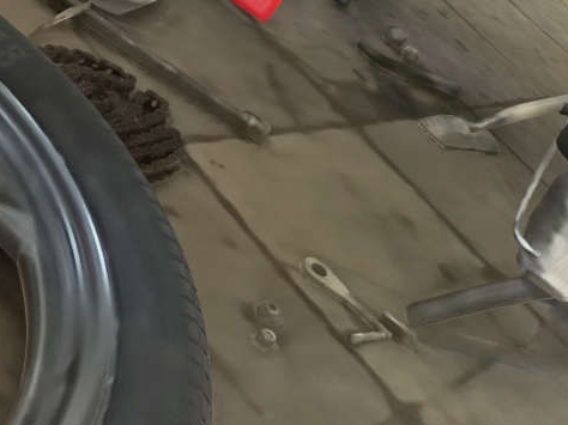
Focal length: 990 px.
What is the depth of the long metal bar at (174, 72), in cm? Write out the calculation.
Physical span ≈ 19.2 cm
Endpoints: (85, 12), (267, 135)
Span in the image = √((267 − 85)² + (135 − 12)²) = 220 px
Depth = focal length × physical span / span in the image = 990 × 19.2 / 220 = 86.4 cm
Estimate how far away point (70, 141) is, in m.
0.596
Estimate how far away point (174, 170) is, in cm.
78.0
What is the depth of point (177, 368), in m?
0.492
